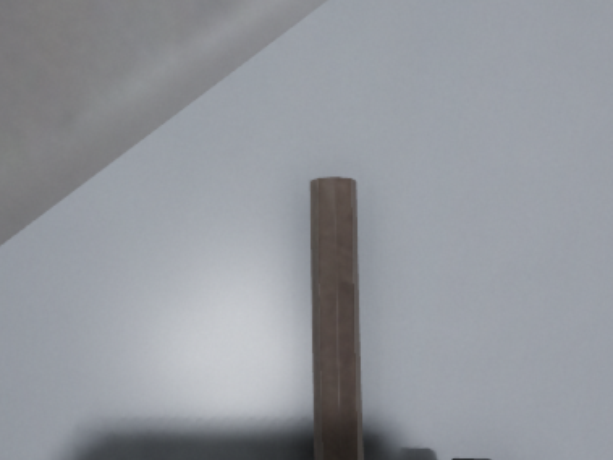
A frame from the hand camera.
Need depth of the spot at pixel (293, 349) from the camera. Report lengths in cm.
It's 15.1 centimetres away.
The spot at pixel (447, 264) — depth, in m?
About 0.155 metres from the camera.
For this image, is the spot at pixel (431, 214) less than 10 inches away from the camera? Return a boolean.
True
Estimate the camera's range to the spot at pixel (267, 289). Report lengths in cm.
Estimated at 15.2 centimetres.
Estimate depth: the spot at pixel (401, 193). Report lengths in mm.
Close to 156 millimetres.
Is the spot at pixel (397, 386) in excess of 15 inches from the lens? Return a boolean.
False
